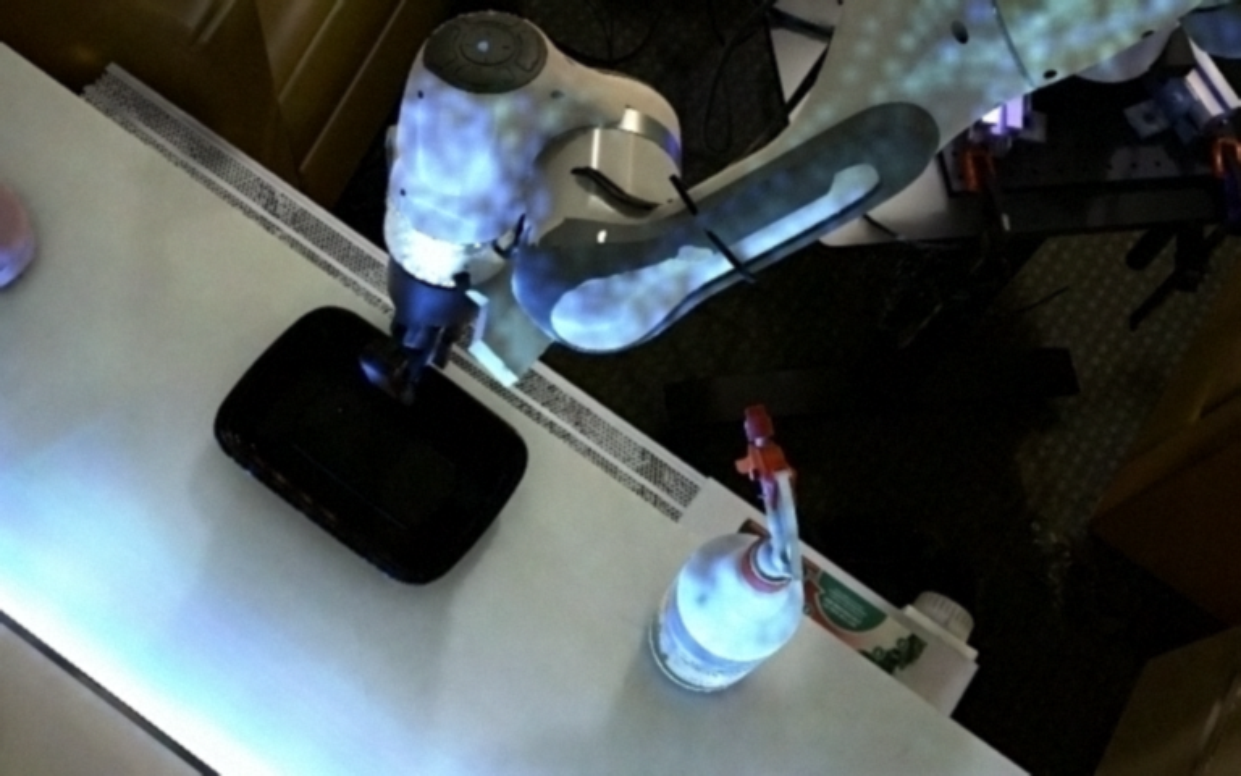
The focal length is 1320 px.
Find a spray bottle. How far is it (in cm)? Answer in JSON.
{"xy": [715, 649], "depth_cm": 87.3}
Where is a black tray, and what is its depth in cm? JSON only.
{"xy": [327, 440], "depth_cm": 105.0}
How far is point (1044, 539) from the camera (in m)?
1.923
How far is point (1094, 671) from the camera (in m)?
1.868
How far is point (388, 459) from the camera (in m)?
1.050
